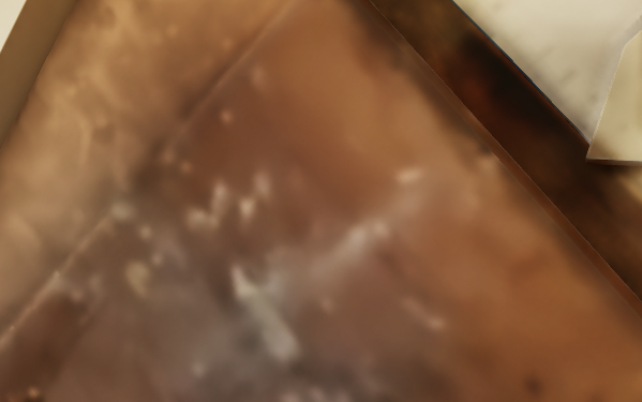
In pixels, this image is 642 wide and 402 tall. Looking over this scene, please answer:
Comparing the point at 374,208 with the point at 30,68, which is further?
the point at 30,68

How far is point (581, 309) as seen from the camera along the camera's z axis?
197 mm

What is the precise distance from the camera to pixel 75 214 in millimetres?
234

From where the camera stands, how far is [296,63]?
0.718ft

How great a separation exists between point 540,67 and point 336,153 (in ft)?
0.267

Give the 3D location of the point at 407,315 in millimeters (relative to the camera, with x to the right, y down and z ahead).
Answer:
(21, 28, 207)

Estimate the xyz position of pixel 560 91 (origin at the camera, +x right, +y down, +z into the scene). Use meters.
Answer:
(0.071, -0.033, 0.257)

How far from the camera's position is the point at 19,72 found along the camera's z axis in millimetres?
232

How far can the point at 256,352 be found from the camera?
21.7 cm

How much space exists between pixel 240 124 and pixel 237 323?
0.051 m

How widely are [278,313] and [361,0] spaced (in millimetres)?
82

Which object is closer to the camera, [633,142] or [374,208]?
[374,208]

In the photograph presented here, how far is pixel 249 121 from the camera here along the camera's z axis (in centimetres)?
22.1

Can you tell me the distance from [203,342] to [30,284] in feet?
0.178

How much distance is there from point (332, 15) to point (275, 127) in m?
0.032

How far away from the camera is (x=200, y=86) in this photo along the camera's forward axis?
226mm

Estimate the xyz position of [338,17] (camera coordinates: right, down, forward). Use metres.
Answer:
(0.004, -0.046, 0.216)

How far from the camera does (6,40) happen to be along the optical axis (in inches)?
8.70

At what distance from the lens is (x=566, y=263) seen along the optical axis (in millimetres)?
198

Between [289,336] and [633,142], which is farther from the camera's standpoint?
[633,142]

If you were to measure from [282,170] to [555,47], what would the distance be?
0.097 meters
